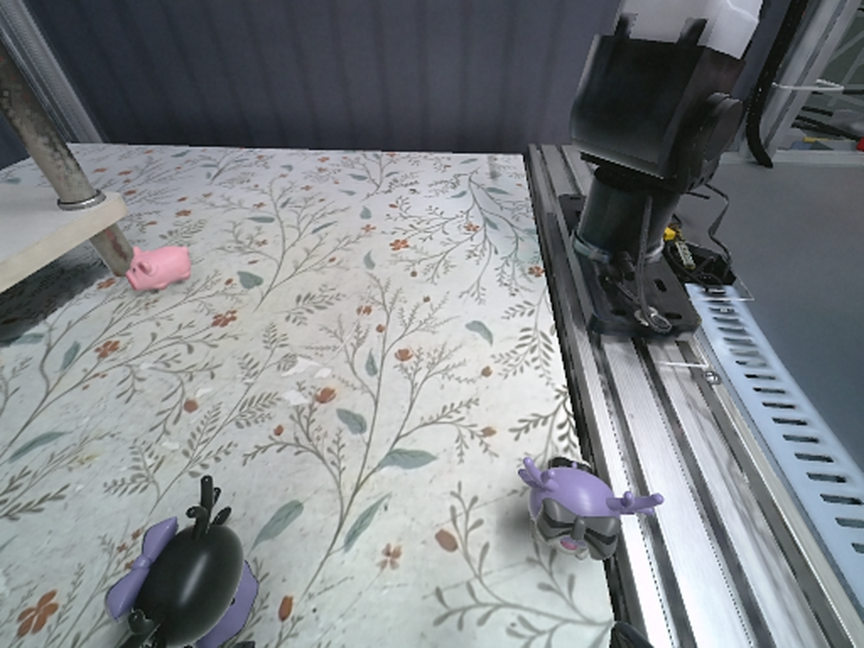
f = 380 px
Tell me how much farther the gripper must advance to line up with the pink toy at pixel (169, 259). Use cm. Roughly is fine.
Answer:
approximately 25 cm
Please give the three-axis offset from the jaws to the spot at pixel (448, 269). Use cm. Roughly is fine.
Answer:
right 2 cm, then up 6 cm, then forward 27 cm
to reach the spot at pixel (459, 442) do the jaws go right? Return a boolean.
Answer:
true
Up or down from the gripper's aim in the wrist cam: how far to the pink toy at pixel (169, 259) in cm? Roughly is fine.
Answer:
up 7 cm
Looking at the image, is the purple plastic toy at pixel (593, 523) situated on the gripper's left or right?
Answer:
right
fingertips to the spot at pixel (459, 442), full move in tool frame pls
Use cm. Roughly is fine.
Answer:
right 2 cm, then down 2 cm, then forward 13 cm
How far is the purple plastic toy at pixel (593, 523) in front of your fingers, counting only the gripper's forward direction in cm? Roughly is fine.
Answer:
approximately 6 cm
